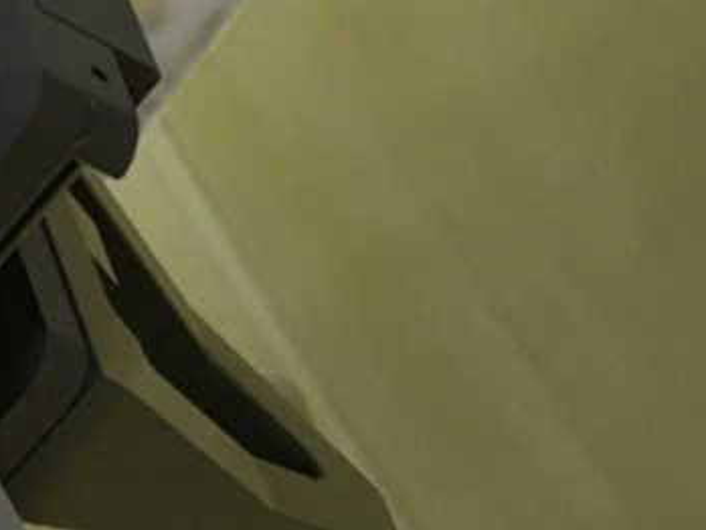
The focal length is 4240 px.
> What is the distance between the camera and pixel 342,344?
637 millimetres
> What is the distance between the camera and pixel 75,316?
447 millimetres
> What is the distance between the camera and pixel 363,150?
653 millimetres
